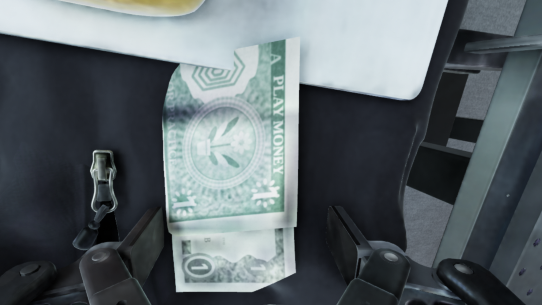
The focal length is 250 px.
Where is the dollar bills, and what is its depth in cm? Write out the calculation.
Pixel: (204, 160)
Opposite edges: (231, 70), (231, 291)
Span in pixels = 291 − 70 = 221 px
True span ≈ 11.0 cm
Depth = focal length × true span ÷ span in pixels = 250 × 11.0 ÷ 221 = 12.4 cm
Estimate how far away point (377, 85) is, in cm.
12.6
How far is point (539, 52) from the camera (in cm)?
13.4
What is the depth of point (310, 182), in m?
0.134
